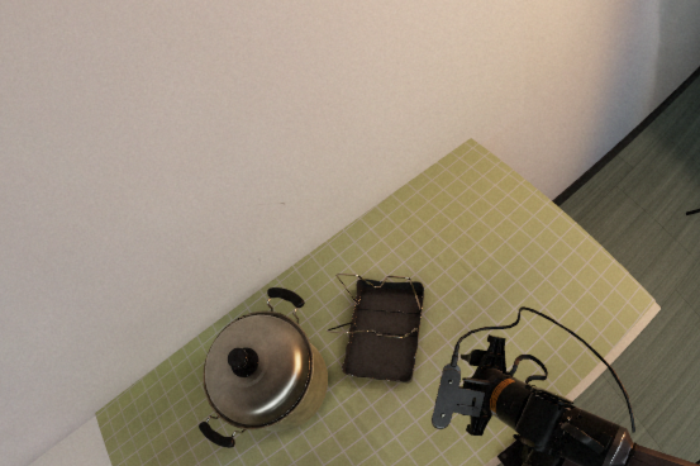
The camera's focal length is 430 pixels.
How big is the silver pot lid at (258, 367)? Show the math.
Actual size ≈ 20.1 cm
Opposite edges: (258, 315), (258, 426)
Size in the image = 426 - 315 = 111 px
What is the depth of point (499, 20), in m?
0.719
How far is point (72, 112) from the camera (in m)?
0.491
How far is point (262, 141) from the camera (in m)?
0.696
